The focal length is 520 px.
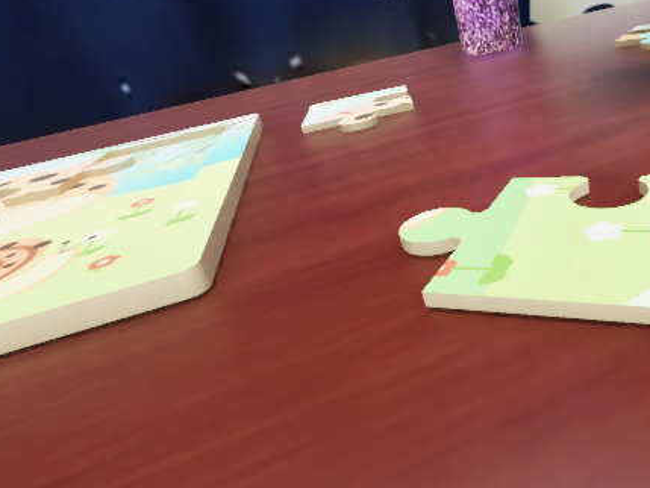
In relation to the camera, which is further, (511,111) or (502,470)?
(511,111)

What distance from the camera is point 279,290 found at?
93 millimetres

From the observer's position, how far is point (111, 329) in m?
0.100

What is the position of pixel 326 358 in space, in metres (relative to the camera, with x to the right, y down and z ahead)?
(0.001, 0.015, 0.071)

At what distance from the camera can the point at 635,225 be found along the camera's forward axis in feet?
0.223

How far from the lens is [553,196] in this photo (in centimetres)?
8.5

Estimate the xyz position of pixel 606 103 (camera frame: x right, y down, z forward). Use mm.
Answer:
(82, -42, 136)

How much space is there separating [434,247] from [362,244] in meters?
0.018

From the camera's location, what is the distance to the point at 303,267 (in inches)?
3.87

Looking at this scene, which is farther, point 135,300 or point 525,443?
point 135,300

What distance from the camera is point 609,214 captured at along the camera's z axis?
2.88 inches

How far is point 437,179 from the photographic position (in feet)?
0.391

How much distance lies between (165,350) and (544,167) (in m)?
0.079

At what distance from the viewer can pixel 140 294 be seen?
3.91 inches

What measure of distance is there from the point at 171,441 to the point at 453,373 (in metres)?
0.032
